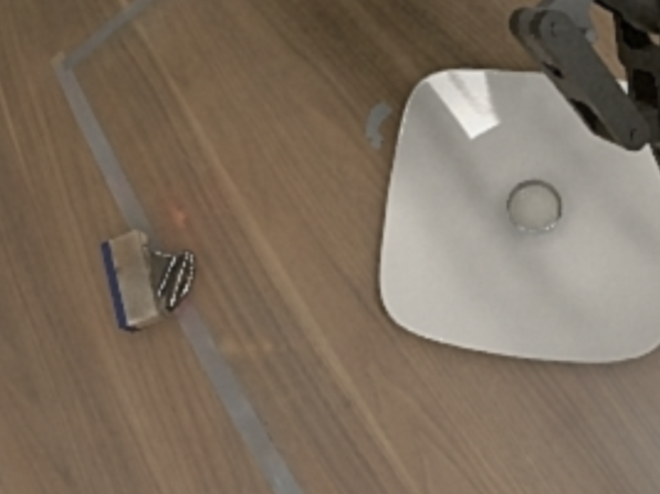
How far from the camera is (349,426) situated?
0.461m

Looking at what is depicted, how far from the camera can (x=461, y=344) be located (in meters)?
0.435

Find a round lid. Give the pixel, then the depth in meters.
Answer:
(535, 208), 0.456 meters

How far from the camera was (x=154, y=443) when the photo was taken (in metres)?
0.502

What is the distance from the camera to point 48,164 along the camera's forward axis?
614 mm

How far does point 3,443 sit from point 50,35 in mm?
431

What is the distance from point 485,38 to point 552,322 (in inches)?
9.29

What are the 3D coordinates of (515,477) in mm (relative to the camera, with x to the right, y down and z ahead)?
(126, 154, 418)

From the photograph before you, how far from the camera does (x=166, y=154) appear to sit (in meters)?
0.571

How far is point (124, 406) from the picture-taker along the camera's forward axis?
0.519m

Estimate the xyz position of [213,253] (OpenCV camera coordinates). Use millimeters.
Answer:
(-93, 4, 531)

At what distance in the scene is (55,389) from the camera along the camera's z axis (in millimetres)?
544

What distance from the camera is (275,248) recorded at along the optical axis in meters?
0.515

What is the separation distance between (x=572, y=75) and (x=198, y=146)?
41.2 centimetres

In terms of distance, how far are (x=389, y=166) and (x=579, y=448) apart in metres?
0.249
